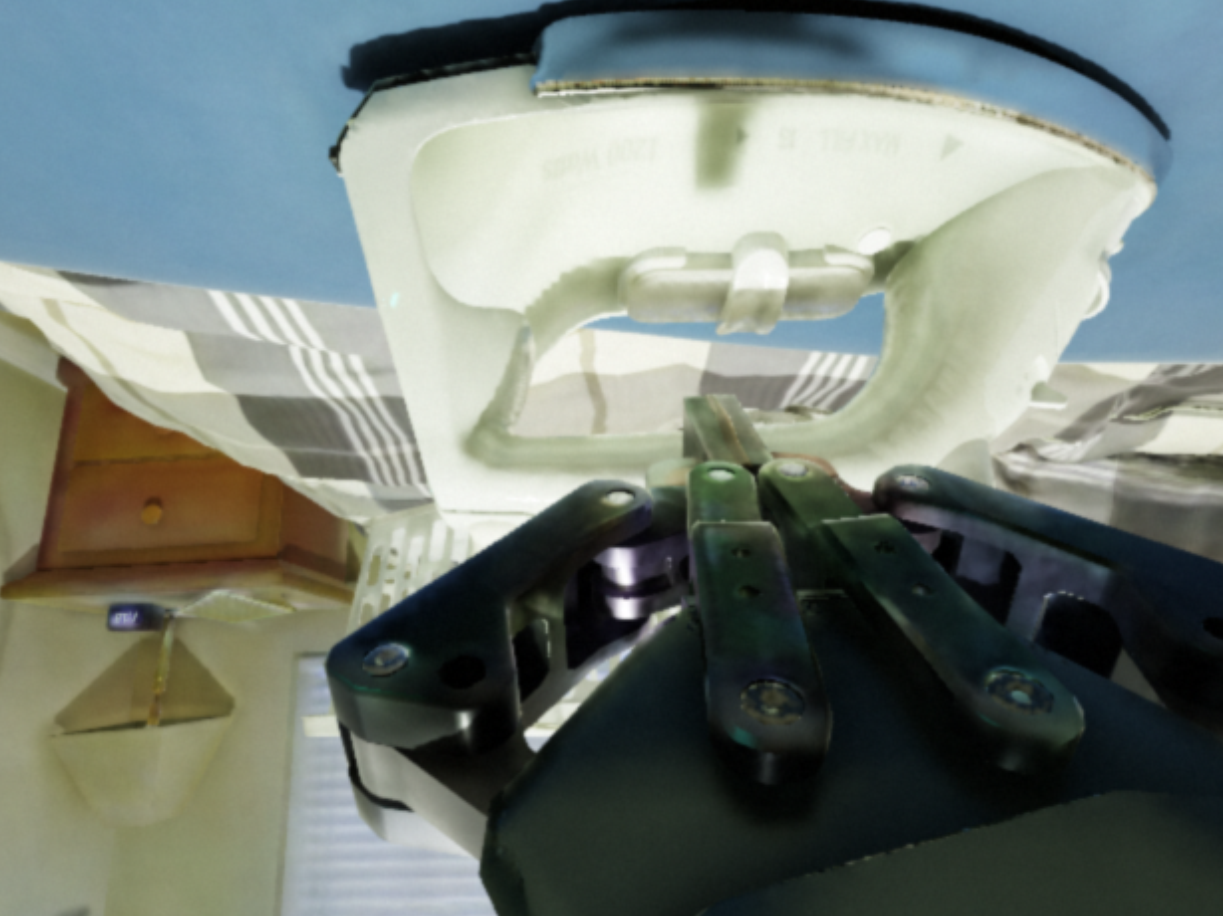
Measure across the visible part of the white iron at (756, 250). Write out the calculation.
Physical size ≈ 21.2 cm
Endpoints: (370, 282), (1131, 219)
Size in pixels = √((1131 - 370)² + (282 - 219)²) = 764 px
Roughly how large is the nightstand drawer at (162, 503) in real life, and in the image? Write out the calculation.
Physical size ≈ 47.9 cm
Endpoints: (64, 509), (260, 498)
Size in pixels = √((260 - 64)² + (509 - 498)²) = 196 px
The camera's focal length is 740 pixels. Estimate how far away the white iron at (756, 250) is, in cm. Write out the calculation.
Depth = focal length × physical size / size in pixels = 740 × 21.2 / 764 = 20.5 cm
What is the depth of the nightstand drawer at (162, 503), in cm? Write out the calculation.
Depth = focal length × physical size / size in pixels = 740 × 47.9 / 196 = 180.8 cm
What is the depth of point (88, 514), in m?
1.73
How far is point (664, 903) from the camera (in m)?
0.06
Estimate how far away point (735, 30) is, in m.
0.18
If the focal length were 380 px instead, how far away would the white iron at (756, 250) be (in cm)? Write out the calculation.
Depth = focal length × physical size / size in pixels = 380 × 21.2 / 764 = 10.5 cm
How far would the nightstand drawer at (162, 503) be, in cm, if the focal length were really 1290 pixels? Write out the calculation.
Depth = focal length × physical size / size in pixels = 1290 × 47.9 / 196 = 315.3 cm
